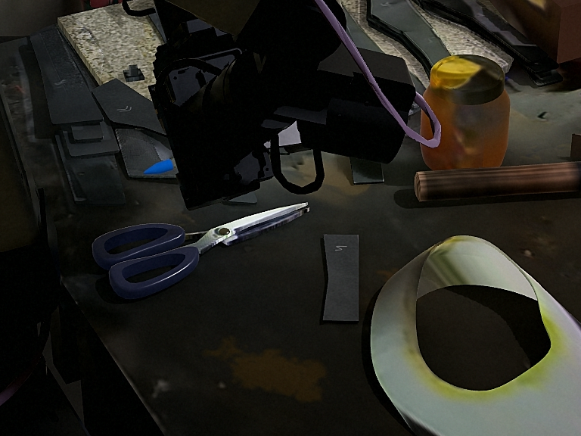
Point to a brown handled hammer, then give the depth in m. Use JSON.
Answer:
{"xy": [501, 180], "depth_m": 1.646}

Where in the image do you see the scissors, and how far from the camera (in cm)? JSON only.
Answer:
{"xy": [124, 289], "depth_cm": 154.2}

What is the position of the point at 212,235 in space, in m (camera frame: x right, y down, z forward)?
(-0.064, 0.014, 1.606)

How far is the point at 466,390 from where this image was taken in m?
1.45

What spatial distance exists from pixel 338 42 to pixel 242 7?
7.0 cm

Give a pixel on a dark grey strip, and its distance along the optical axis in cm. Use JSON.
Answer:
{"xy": [343, 307], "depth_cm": 153.7}

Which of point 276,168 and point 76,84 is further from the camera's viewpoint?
point 76,84

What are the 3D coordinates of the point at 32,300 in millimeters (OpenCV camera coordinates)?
(-176, 57, 1342)

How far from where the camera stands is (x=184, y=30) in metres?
1.48

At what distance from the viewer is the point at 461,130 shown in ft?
5.39

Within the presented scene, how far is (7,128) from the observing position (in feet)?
4.24

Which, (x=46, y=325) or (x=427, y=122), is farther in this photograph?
(x=427, y=122)

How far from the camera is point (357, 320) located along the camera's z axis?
1.52 metres

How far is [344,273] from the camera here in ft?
5.16

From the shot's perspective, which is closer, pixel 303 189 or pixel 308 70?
pixel 308 70

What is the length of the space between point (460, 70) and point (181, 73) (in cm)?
34.6

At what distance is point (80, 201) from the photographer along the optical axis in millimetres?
1652

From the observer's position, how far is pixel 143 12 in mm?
1535

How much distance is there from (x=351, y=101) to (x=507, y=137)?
1.290 feet

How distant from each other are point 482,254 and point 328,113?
30.2 cm
